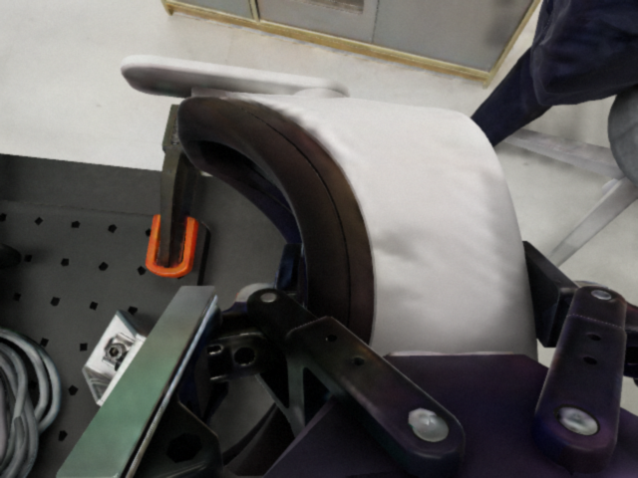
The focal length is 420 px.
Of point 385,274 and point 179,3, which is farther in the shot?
point 179,3

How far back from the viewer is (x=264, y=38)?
115.0 centimetres

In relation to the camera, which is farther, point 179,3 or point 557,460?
point 179,3

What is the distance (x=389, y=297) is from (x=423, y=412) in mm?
60

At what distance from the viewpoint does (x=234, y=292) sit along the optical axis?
0.278 m

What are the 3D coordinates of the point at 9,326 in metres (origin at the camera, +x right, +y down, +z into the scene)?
(-0.194, 0.055, 0.264)

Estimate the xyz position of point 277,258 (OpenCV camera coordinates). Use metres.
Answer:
(-0.028, 0.013, 0.283)

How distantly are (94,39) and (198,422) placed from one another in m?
1.369

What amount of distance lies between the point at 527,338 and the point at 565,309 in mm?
17

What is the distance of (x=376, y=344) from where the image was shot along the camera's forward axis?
0.128 meters

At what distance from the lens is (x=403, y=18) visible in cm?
95.7

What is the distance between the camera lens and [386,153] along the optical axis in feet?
0.476

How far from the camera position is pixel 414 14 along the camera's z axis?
938mm

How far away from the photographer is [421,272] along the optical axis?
13.4 centimetres

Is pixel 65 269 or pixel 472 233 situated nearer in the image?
pixel 472 233

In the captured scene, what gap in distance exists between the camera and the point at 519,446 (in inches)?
2.86

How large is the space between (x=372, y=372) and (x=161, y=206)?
0.208m
